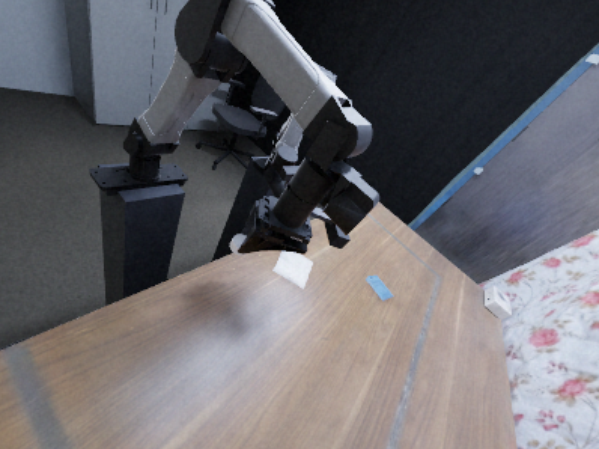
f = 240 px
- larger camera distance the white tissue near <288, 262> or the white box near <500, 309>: The white box.
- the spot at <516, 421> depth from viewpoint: 59.6cm.
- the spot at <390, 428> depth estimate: 43.0cm.
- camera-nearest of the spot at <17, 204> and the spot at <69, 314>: The spot at <69, 314>.
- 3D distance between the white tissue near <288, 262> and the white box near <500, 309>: 88.4cm.
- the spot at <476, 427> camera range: 52.1cm.
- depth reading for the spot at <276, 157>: 61.3cm.
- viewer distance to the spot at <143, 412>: 29.5cm.
